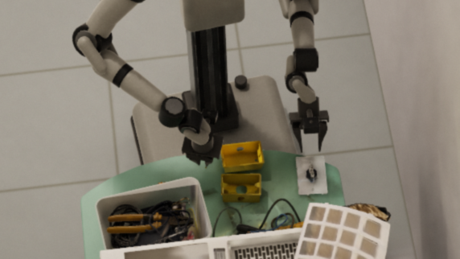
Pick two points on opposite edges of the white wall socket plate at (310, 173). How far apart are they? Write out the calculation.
Physical size ≈ 7.6 cm
Edge pixels: (297, 176), (325, 174)
Apparent size = √((325 − 297)² + (176 − 174)²) = 28 px
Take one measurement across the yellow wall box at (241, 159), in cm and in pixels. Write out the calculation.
Physical size ≈ 7.6 cm
Edge pixels: (240, 142), (243, 170)
Apparent size = √((243 − 240)² + (170 − 142)²) = 28 px
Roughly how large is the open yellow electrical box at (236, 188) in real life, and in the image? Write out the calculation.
Physical size ≈ 10.9 cm
Edge pixels: (221, 188), (261, 188)
Apparent size = 261 − 221 = 40 px
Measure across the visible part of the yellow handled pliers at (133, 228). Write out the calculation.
Physical size ≈ 11.7 cm
Edge pixels: (107, 230), (152, 228)
Apparent size = √((152 − 107)² + (230 − 228)²) = 45 px
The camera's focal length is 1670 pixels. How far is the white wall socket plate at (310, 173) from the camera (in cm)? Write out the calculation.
Distance from the camera = focal length × physical size / apparent size = 1670 × 7.6 / 28 = 453.3 cm
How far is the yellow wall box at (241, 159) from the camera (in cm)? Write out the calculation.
Distance from the camera = focal length × physical size / apparent size = 1670 × 7.6 / 28 = 453.3 cm
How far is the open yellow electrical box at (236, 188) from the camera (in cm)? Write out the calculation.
Distance from the camera = focal length × physical size / apparent size = 1670 × 10.9 / 40 = 455.1 cm
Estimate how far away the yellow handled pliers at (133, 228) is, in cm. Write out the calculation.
Distance from the camera = focal length × physical size / apparent size = 1670 × 11.7 / 45 = 434.2 cm
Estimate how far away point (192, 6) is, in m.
4.46
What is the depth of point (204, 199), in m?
4.46
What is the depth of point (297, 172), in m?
4.49
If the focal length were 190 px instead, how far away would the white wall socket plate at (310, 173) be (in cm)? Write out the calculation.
Distance from the camera = focal length × physical size / apparent size = 190 × 7.6 / 28 = 51.6 cm
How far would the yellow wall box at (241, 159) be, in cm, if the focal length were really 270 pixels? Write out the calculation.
Distance from the camera = focal length × physical size / apparent size = 270 × 7.6 / 28 = 73.3 cm
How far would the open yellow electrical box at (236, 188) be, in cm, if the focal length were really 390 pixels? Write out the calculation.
Distance from the camera = focal length × physical size / apparent size = 390 × 10.9 / 40 = 106.3 cm
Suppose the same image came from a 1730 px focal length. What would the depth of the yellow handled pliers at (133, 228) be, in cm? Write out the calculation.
Distance from the camera = focal length × physical size / apparent size = 1730 × 11.7 / 45 = 449.8 cm
